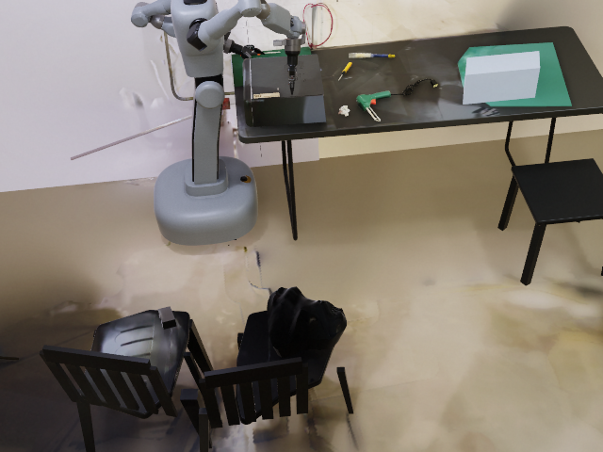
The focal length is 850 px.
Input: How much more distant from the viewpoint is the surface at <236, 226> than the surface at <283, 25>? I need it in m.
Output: 0.80 m
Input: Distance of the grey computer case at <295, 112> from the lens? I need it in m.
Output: 4.02 m
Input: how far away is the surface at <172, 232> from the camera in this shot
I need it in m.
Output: 4.48 m
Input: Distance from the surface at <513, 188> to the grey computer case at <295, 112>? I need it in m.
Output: 1.25 m
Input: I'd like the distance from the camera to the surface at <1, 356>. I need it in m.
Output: 4.09 m
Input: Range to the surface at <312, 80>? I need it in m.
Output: 4.06 m
